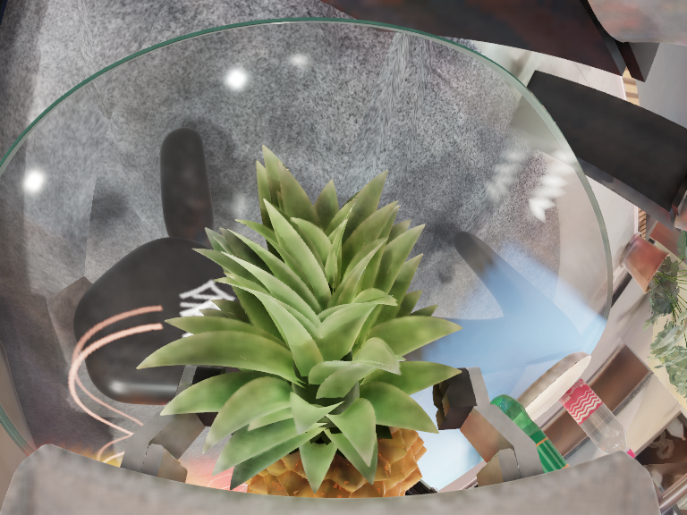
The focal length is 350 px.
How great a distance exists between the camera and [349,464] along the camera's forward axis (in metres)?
0.12

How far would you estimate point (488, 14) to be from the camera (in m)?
0.21

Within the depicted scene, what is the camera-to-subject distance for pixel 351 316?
0.255 feet

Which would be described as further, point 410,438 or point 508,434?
point 410,438

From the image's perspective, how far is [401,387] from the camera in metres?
0.11

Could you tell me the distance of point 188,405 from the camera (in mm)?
89

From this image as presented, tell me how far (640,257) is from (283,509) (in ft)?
6.57

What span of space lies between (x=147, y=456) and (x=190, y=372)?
0.04 m

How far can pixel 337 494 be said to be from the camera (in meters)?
0.11

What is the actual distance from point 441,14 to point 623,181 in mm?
413

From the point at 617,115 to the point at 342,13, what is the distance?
1.587ft

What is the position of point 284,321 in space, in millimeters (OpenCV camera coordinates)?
(-14, 15, 80)

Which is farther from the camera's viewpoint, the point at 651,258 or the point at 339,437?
the point at 651,258

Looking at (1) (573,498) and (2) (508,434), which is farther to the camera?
(2) (508,434)

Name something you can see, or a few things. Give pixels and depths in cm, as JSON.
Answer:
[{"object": "pineapple", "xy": [309, 398], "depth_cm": 10.7}, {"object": "cream plate", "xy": [556, 376], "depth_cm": 40.0}, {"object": "potted plant", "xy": [643, 258], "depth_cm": 132.5}]

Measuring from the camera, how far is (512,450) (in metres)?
0.09

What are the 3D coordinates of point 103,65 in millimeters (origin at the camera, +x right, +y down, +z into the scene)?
(-302, -241, 319)

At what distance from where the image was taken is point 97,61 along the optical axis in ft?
1.03
